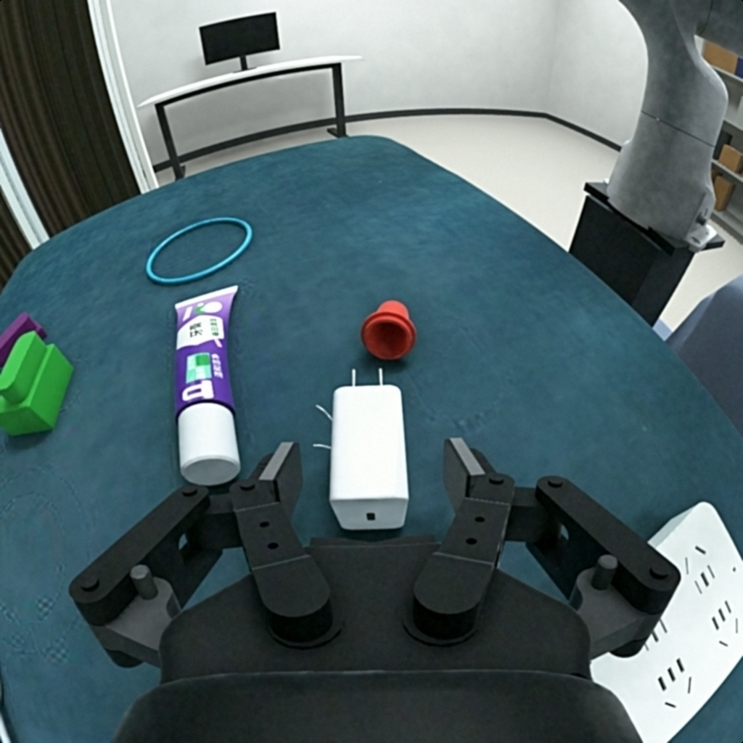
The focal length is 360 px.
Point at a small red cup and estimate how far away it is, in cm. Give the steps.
Location: (400, 337)
Endpoints: (369, 351), (408, 316)
Apparent span = √((408 - 369)² + (351 - 316)²) = 52 px
True span ≈ 3.2 cm
Distance from the camera = focal length · true span / apparent span = 360 · 3.2 / 52 = 22.2 cm
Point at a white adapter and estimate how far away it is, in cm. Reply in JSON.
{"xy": [376, 477], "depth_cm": 12.9}
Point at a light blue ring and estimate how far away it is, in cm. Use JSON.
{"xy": [249, 233], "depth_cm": 32.9}
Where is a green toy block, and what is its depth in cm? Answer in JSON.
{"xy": [26, 368], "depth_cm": 17.9}
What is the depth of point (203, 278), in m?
0.29
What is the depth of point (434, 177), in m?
0.41
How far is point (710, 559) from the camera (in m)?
0.10
